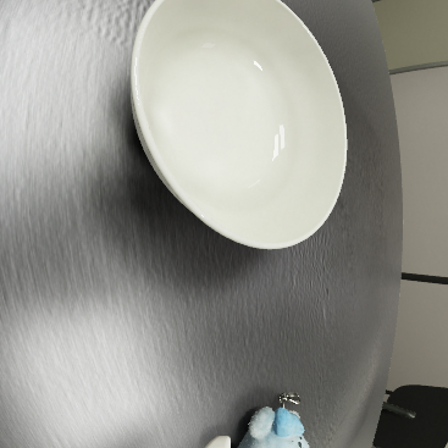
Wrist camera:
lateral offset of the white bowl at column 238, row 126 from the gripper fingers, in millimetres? Should be 19 millimetres to the left.
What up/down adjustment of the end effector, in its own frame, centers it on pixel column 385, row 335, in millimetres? The gripper should go 172 millimetres down.
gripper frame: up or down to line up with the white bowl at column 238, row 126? Move up.
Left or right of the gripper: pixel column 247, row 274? Going by the photo, left.
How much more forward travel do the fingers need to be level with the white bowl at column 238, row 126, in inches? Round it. Still 4 inches.
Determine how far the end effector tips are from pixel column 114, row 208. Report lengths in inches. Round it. Pixel column 114, row 208 is 5 inches away.
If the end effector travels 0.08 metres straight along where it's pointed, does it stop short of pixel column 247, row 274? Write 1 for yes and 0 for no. 1
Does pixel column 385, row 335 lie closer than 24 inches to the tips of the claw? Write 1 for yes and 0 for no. 1
